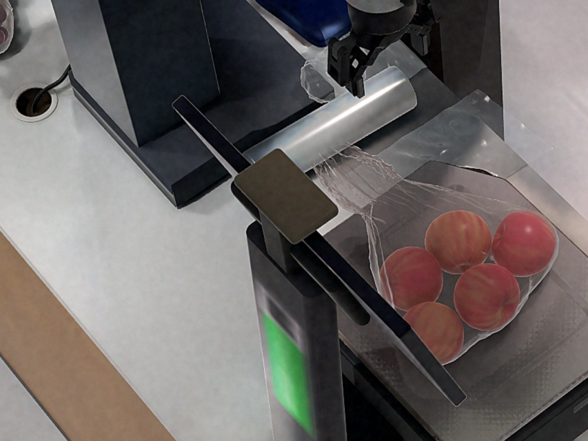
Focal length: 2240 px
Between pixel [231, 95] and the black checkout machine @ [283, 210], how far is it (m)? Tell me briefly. Approximately 0.77 meters.
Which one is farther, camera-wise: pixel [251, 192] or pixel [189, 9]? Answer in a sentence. The more distant is pixel [189, 9].
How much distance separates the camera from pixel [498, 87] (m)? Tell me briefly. Estimated at 3.56 meters.
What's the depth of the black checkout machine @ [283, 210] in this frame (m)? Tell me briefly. 2.26 meters.
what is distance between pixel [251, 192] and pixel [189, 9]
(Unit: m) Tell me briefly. Around 0.61 meters.
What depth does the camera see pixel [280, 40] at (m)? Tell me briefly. Estimated at 3.08 meters.
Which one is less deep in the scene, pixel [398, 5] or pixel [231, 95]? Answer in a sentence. That would be pixel [398, 5].
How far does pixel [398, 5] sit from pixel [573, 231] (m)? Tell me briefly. Estimated: 0.61 meters.
